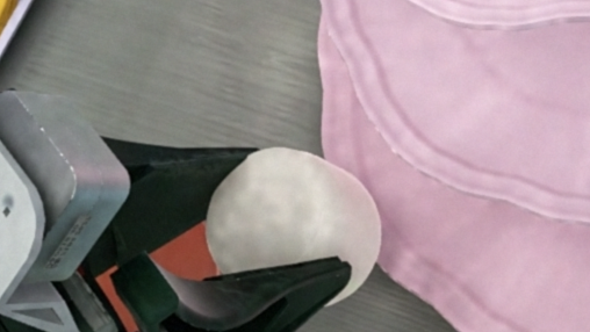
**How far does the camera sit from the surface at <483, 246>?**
approximately 75.2 cm

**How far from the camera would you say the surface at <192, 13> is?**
approximately 84.3 cm

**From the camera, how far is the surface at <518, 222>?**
approximately 75.5 cm

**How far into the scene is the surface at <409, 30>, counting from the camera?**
approximately 69.2 cm

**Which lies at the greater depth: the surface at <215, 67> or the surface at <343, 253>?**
the surface at <215, 67>

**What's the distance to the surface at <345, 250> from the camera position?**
approximately 68.1 cm

